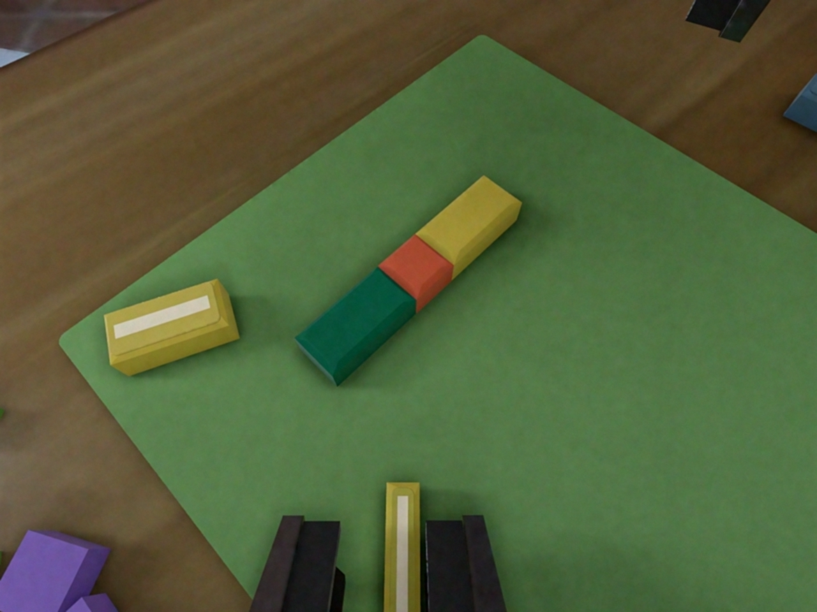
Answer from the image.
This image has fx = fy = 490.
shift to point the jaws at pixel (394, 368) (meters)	0.001 to the right / 0.015 up
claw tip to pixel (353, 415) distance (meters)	0.040
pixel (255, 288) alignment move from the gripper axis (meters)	0.042 to the left / 0.031 up
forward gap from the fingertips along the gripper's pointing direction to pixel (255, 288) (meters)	0.070
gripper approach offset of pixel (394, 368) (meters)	0.049
